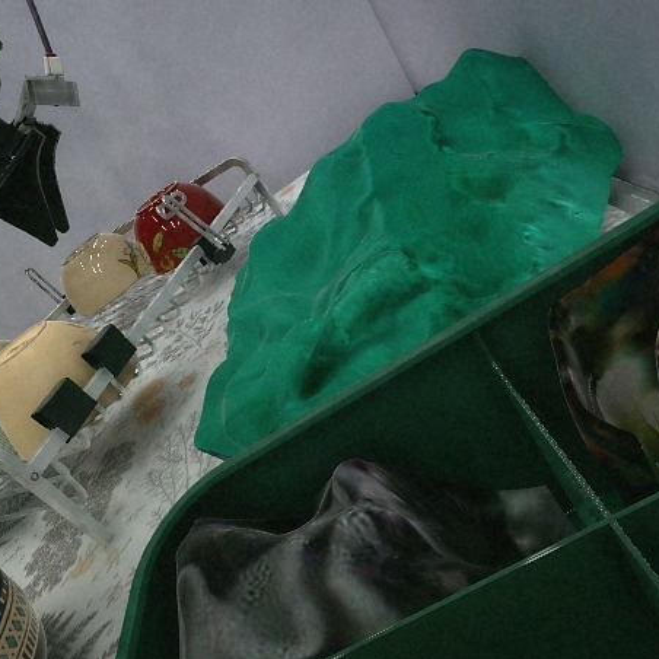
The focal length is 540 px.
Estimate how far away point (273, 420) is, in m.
0.256
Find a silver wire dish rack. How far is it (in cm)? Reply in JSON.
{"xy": [111, 360], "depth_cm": 37.6}
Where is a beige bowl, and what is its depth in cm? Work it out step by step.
Location: (105, 279)
Opposite edges: (81, 245), (119, 295)
Size in the image = √((119 − 81)² + (295 − 245)²) = 63 px
Actual size ≈ 7.6 cm
Distance = focal length × actual size ÷ size in the image = 540 × 7.6 ÷ 63 = 65.1 cm
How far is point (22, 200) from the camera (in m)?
0.587
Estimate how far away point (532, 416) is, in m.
0.136
